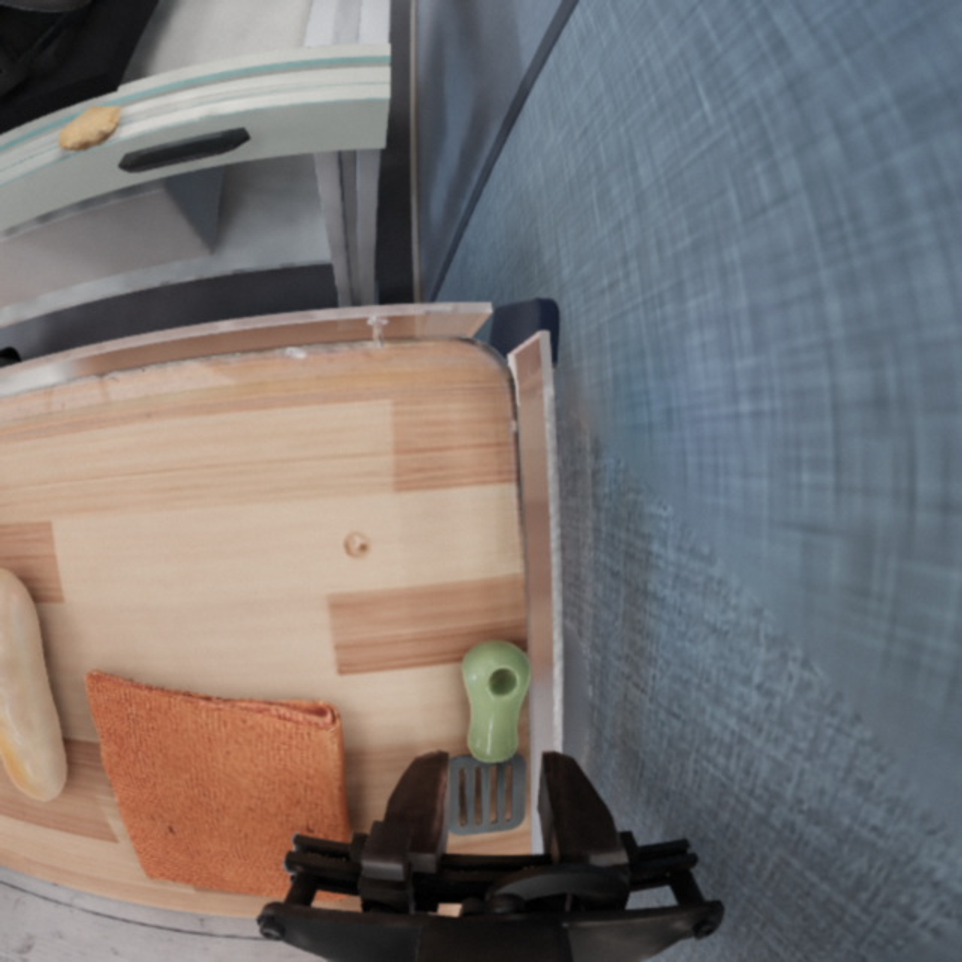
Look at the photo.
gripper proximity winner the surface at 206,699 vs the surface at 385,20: The surface at 206,699
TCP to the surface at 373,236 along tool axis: 22.4 centimetres
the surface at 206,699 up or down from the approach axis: Up
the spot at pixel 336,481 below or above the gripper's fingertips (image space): Above
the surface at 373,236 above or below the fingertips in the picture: Above
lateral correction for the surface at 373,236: Left
